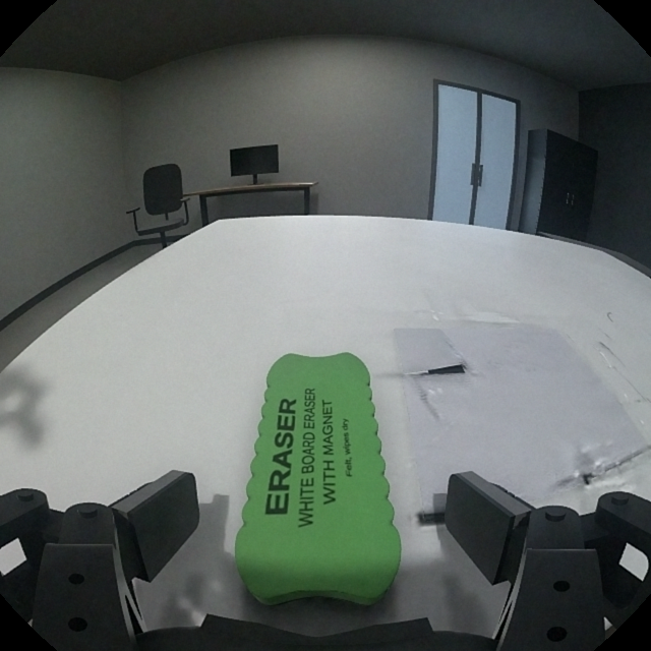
what depth is the green eraser near x=316, y=548 at -> 2.8 in
what depth is the point at x=419, y=334 at -> 8.4 in
what depth is the point at x=124, y=415 at -> 5.4 in
what depth is the point at x=383, y=396 at -> 6.3 in
what depth is the point at x=236, y=439 at -> 5.2 in
what depth is the point at x=367, y=549 at -> 2.8 in
What's the camera depth reading for the point at x=569, y=437? -> 4.6 in
Camera distance of the point at x=106, y=288? -> 12.4 in
